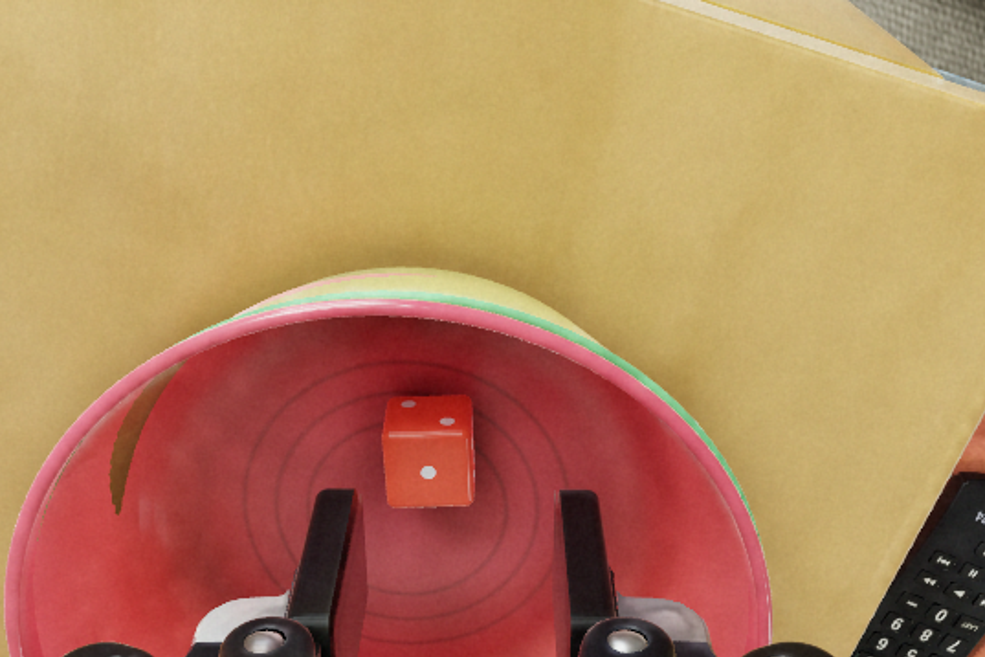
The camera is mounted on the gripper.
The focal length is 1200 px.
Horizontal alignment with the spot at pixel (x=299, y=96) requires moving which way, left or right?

left

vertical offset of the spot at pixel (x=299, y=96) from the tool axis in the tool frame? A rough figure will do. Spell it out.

up: six centimetres

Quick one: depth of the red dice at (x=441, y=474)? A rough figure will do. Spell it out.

twenty-one centimetres

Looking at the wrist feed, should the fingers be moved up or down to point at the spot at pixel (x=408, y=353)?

up

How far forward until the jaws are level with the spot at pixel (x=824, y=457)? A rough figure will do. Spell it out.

four centimetres

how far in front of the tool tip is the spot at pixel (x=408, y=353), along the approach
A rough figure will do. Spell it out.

three centimetres

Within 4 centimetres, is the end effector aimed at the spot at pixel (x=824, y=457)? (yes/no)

no

